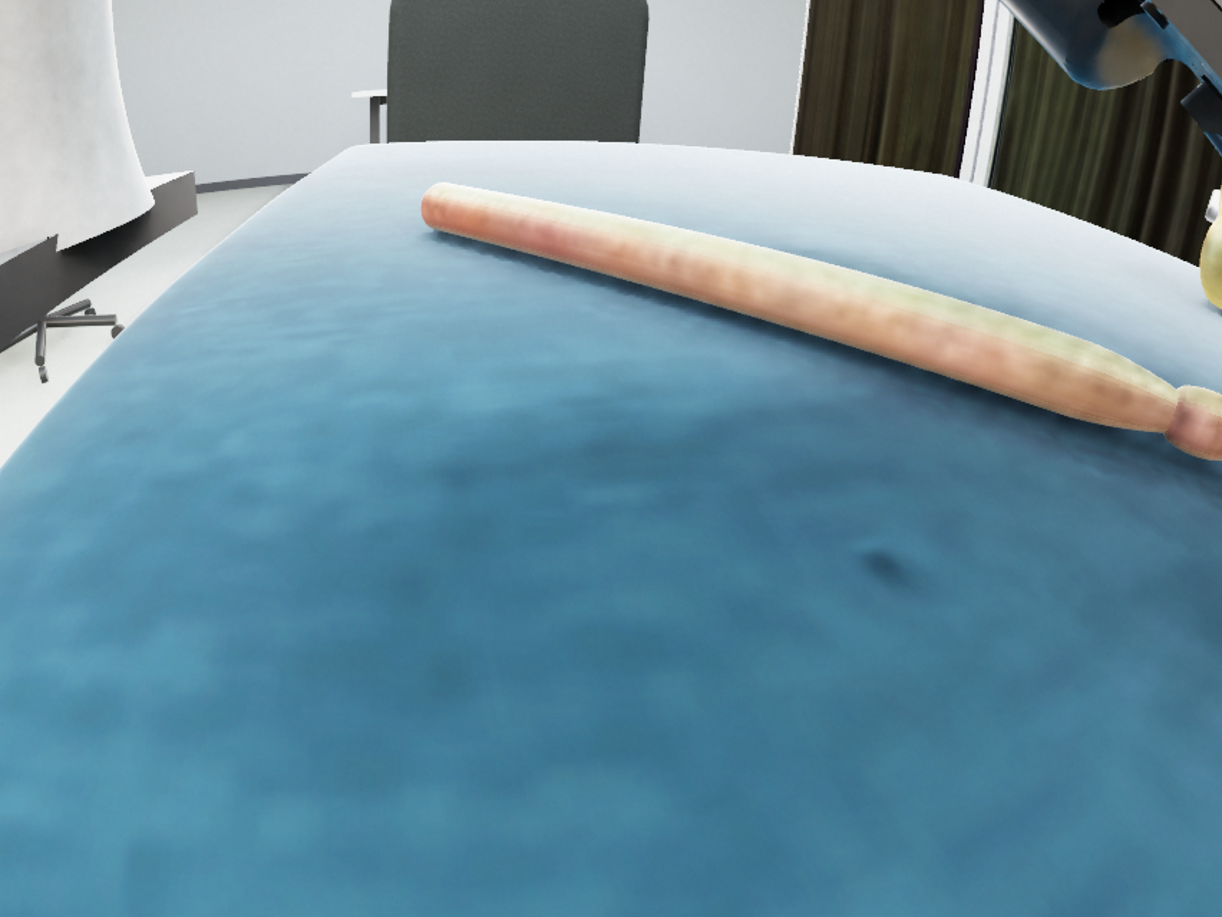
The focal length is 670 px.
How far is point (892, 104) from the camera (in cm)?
94.3
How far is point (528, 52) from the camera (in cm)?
96.7
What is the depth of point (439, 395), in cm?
11.0
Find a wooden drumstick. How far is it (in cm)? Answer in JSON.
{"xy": [864, 304], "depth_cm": 13.5}
